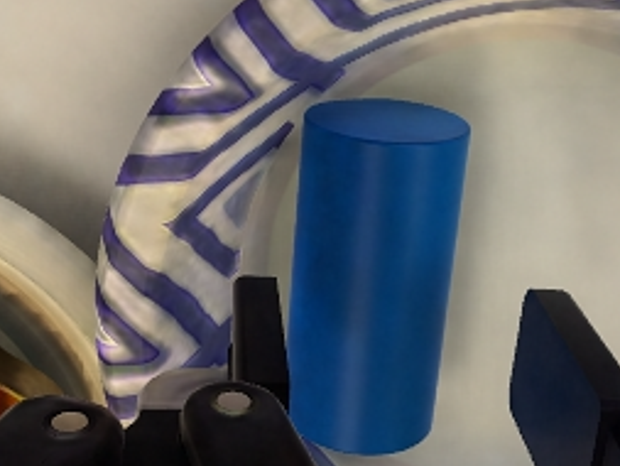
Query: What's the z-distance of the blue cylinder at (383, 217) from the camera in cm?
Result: 17.8
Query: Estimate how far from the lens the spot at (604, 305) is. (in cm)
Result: 21.6
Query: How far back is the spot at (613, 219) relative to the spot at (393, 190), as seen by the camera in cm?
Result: 3.3
